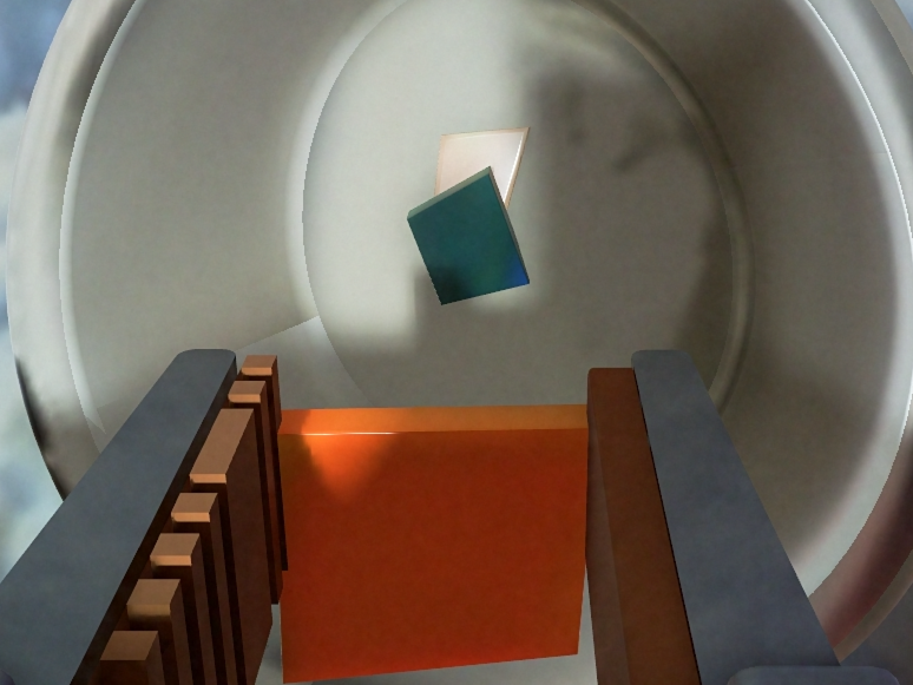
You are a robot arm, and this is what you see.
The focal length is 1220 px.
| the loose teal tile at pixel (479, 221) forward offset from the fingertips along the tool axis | 8.4 cm |
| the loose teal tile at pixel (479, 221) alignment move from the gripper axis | right 0.1 cm / down 1.0 cm |
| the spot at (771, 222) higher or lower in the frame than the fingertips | higher |
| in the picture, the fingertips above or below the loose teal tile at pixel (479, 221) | below |
